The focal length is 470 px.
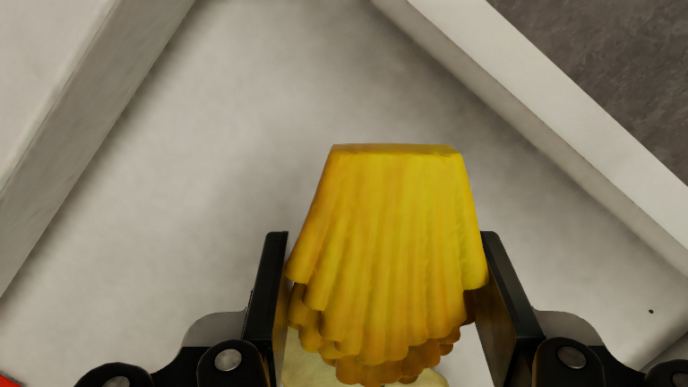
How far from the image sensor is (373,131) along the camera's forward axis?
22.8 cm

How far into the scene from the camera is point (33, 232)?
0.324ft

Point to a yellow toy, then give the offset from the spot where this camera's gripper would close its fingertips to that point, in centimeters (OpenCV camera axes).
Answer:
(401, 210), offset (0.3, -1.3, -2.4)

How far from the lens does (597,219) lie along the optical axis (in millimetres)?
237

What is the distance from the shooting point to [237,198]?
241 millimetres

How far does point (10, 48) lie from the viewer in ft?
0.213

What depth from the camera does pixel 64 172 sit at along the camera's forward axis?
0.297 feet

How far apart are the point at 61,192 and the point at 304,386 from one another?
162 mm

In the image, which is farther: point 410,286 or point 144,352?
point 144,352

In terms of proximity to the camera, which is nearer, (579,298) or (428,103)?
(428,103)

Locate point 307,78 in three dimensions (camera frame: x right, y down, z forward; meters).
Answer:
(-0.017, -0.055, 0.221)

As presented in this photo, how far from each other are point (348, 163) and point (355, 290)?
31 mm

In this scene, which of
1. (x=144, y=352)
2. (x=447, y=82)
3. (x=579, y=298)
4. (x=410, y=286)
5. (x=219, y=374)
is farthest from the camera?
(x=144, y=352)

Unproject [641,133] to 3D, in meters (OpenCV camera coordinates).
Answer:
(0.590, -0.118, 0.922)

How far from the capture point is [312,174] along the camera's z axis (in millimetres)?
236

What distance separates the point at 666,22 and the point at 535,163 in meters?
0.858

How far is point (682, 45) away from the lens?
2.852 feet

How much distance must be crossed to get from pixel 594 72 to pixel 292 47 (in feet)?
2.806
